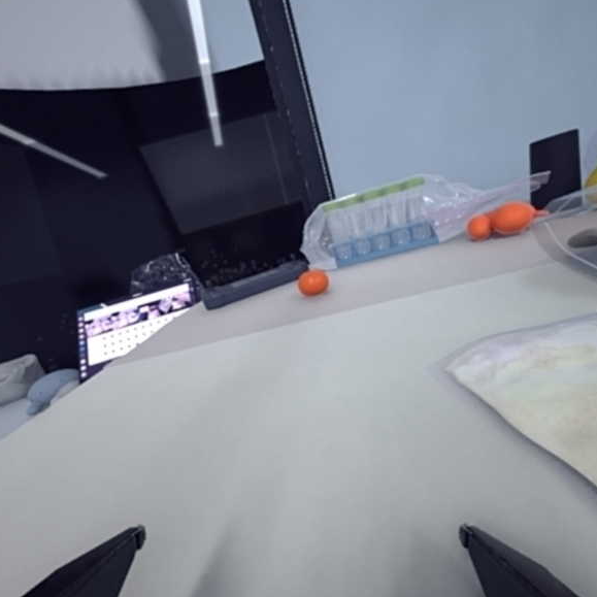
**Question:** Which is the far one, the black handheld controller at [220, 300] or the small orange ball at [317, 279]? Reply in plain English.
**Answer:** Looks like the black handheld controller.

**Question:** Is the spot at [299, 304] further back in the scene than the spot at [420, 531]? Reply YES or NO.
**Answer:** YES.

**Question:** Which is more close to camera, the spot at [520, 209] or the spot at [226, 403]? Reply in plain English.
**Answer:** The spot at [226, 403] is closer.

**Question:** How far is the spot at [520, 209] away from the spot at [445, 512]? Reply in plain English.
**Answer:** About 43.8 cm, straight-line.

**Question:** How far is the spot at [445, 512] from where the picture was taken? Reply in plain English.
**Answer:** 8.7 cm from the camera.

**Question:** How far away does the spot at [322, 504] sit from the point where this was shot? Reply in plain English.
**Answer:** It's 10.2 cm away.

